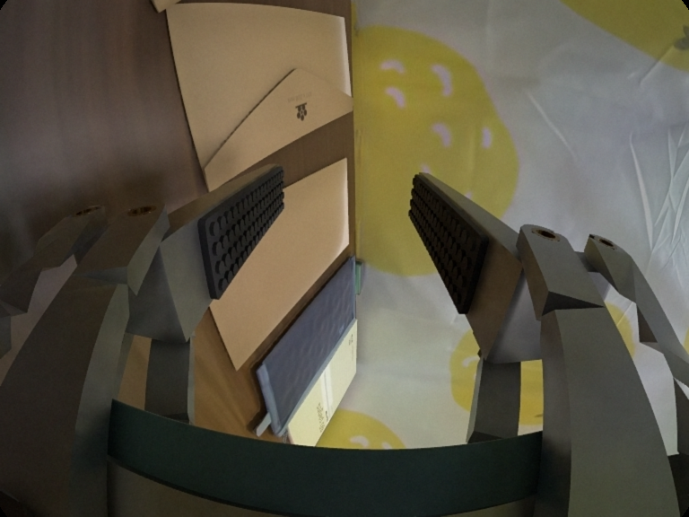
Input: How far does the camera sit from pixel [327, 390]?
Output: 14.9 inches.
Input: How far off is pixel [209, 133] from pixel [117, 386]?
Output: 5.4 inches.
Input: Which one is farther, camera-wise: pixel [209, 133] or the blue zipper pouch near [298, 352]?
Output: The blue zipper pouch near [298, 352].
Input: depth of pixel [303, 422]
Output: 12.7 inches.
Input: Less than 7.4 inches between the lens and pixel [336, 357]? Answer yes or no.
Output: No.
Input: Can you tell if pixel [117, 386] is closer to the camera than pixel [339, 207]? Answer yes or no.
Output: Yes.
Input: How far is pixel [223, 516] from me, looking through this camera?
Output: 0.4 inches.
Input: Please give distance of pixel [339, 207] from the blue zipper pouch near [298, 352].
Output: 6.2 inches.
